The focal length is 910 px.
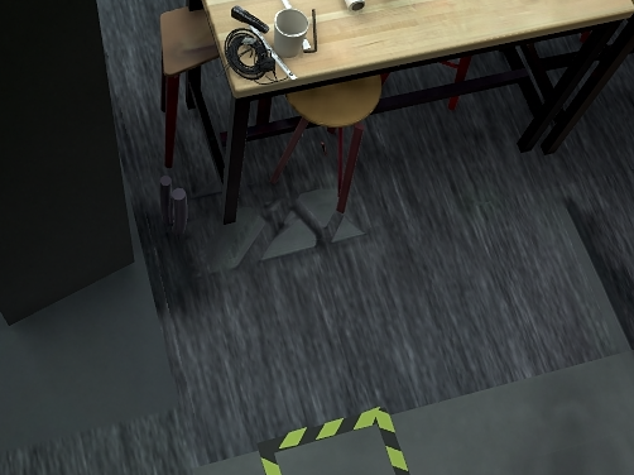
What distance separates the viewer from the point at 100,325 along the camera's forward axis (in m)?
3.294

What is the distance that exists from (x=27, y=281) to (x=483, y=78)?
1.910 meters

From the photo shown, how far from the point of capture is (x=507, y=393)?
339.5 centimetres

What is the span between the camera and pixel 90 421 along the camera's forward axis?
3159 millimetres

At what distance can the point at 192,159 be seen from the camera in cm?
359.9

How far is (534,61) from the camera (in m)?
3.725

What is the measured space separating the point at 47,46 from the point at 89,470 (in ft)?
5.379

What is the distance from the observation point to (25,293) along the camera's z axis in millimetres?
3090

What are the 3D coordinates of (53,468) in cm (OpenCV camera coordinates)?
(-89.1, 78.0, 308.4)

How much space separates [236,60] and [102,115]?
1.518ft

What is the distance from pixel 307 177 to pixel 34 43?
176.6 centimetres

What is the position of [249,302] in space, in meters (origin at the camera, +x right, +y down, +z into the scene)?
(-0.252, 0.242, 3.401)

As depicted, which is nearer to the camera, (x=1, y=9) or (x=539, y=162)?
(x=1, y=9)

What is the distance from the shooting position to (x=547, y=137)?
12.325 feet

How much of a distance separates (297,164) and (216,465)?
1.215 meters

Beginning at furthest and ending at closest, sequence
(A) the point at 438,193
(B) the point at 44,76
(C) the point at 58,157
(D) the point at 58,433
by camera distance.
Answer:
(A) the point at 438,193 → (D) the point at 58,433 → (C) the point at 58,157 → (B) the point at 44,76

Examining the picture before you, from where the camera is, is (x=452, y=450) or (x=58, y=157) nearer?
(x=58, y=157)

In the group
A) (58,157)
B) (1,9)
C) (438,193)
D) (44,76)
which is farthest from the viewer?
(438,193)

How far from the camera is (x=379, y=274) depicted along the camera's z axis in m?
3.512

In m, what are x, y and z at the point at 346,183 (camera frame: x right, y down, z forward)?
(0.110, -0.199, 3.384)

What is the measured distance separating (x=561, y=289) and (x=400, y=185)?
75.0cm

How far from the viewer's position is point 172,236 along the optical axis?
11.359 ft
